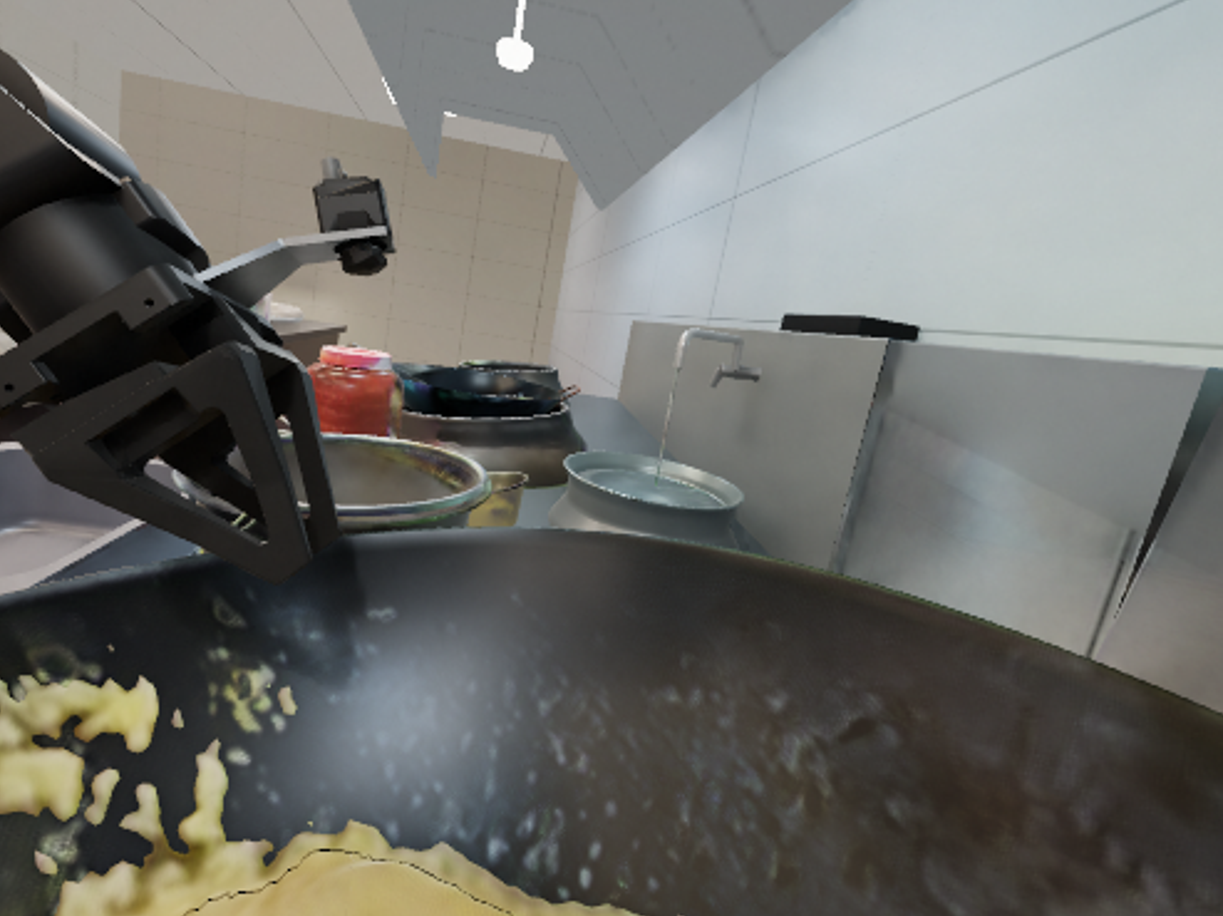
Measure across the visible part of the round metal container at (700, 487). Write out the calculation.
Physical span ≈ 34.6 cm
Opposite edges: (565, 459), (741, 503)
Span in pixels = √((741 - 565)² + (503 - 459)²) = 181 px
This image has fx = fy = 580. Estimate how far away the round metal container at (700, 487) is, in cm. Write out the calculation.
Distance from the camera = focal length · physical span / span in pixels = 580 · 34.6 / 181 = 110.9 cm
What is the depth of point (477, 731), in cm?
31.0
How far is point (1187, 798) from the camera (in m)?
0.198
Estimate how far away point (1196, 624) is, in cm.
47.4
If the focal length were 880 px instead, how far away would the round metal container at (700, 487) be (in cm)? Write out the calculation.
Distance from the camera = focal length · physical span / span in pixels = 880 · 34.6 / 181 = 168.2 cm
